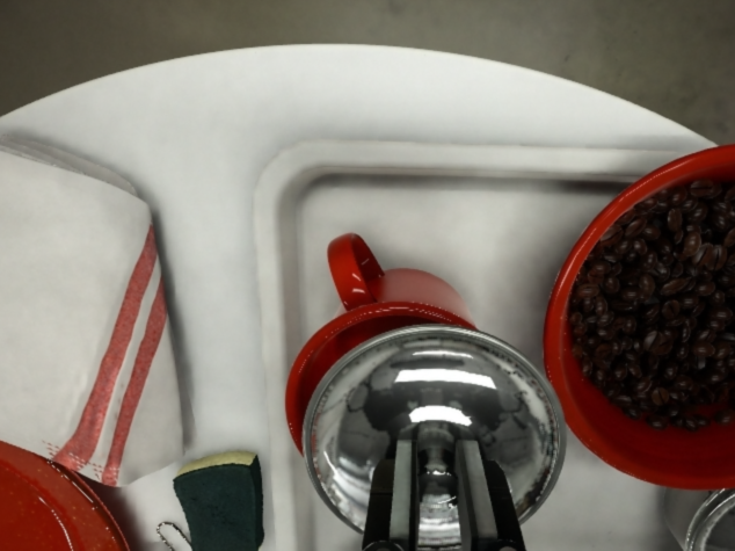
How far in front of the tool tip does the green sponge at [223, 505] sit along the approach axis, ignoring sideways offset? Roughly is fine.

around 9 centimeters

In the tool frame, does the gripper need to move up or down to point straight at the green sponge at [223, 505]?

down

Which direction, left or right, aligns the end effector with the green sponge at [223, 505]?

left

